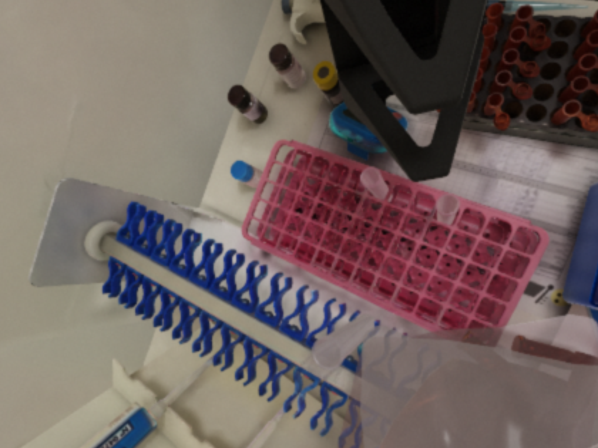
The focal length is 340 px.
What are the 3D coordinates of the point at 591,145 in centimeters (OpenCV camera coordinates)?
(25.2, -6.6, 29.8)

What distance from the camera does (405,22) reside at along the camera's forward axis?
7.28 inches

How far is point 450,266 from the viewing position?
0.326 metres

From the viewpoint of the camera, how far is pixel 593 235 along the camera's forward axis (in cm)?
26.7

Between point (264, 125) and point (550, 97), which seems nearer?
point (550, 97)

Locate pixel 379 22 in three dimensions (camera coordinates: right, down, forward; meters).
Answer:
(0.026, -0.064, 0.117)

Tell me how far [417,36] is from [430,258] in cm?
20.6

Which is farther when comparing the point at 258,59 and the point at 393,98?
the point at 258,59

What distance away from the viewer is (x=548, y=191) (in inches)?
12.16

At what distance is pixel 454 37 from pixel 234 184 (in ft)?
1.159

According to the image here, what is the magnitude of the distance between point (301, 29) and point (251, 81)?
0.270 ft

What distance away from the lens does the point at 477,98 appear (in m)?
0.318

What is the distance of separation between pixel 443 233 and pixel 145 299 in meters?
0.288

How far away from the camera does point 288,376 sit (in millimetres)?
380

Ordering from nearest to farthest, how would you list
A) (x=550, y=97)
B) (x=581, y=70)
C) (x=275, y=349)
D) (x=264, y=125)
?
(x=275, y=349), (x=581, y=70), (x=550, y=97), (x=264, y=125)

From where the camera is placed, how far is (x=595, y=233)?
26.3cm

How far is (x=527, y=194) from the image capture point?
31.5 centimetres

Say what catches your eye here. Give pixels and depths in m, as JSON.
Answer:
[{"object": "orange microtube", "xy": [557, 120], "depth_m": 0.289}, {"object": "pink tube rack", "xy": [342, 276], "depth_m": 0.335}]
